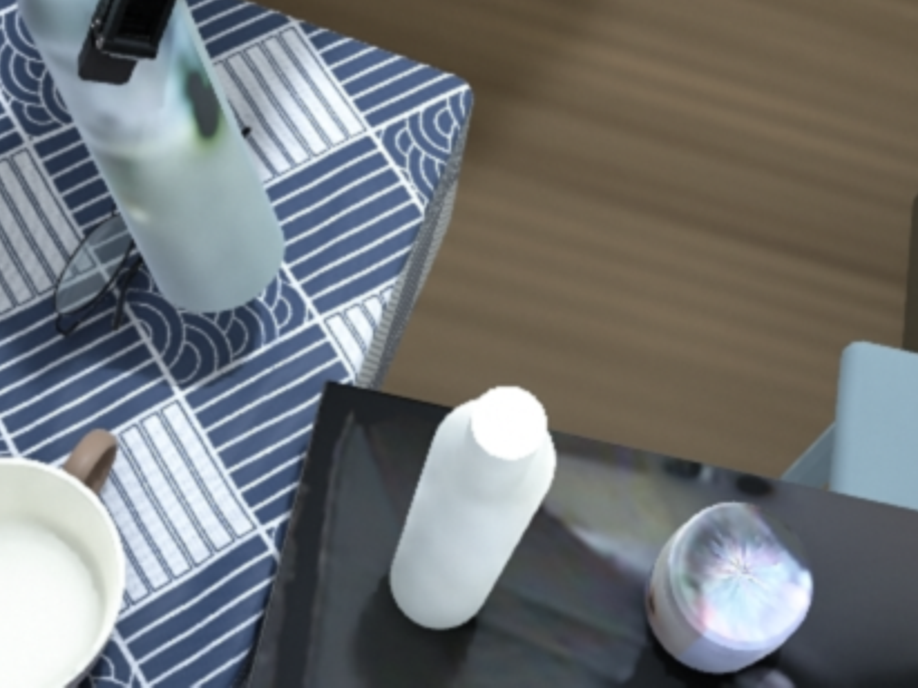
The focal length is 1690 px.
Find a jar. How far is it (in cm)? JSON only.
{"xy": [749, 584], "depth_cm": 67.8}
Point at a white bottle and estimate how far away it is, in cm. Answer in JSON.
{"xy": [470, 528], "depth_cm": 56.5}
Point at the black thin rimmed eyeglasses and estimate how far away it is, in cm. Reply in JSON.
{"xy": [92, 275], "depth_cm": 78.7}
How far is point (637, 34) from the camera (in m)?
1.837
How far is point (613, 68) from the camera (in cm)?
181.2
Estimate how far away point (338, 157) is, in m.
0.864
